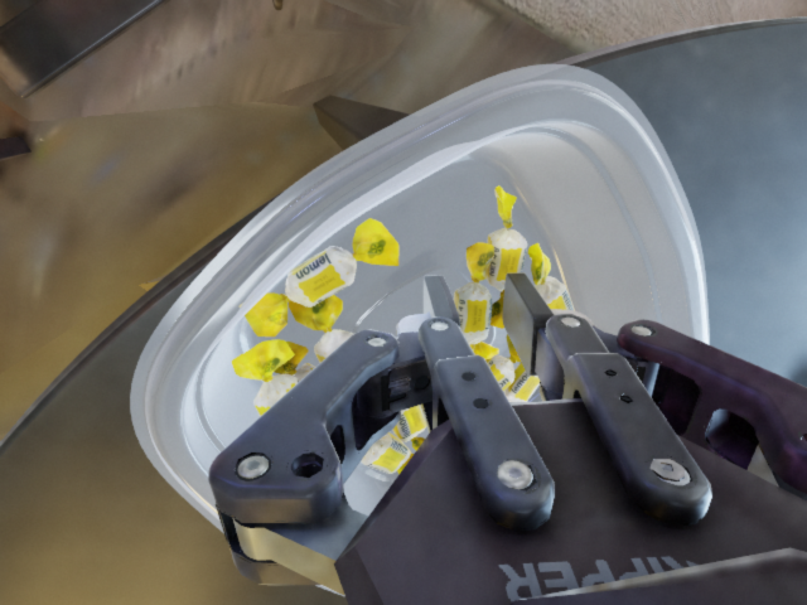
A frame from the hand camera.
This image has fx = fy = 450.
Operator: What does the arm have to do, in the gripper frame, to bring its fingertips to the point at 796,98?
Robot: Right by 14.3 cm / up by 6.7 cm / forward by 4.9 cm
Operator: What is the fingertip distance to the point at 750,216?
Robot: 15.0 cm
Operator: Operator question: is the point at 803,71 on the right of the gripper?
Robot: Yes
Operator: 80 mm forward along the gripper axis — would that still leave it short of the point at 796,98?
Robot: No
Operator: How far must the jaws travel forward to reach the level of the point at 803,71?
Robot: 4.9 cm
